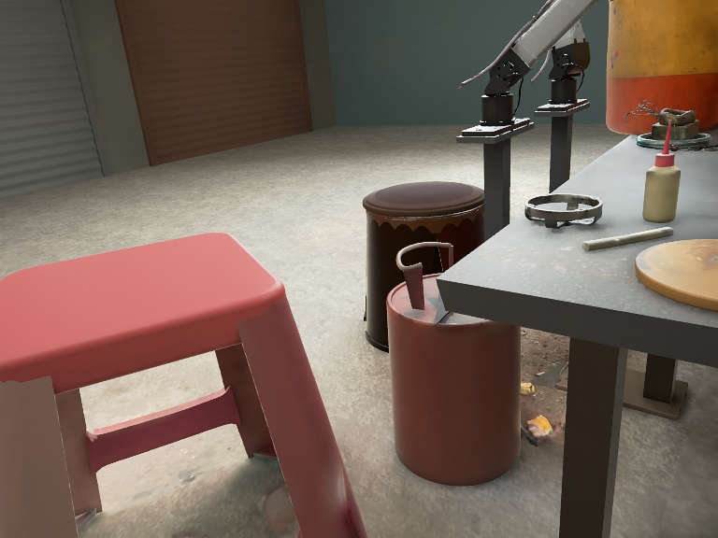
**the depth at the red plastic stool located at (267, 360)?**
0.607 m

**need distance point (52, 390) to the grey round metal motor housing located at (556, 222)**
0.646 m

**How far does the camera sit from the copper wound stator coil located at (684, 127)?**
1.271 m

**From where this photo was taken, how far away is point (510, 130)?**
1.115 m

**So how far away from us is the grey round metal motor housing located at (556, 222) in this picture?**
0.777 m

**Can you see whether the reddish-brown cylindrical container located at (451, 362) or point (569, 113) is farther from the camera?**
point (569, 113)

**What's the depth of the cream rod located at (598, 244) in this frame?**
0.701 m

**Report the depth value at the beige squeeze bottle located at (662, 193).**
0.767 m

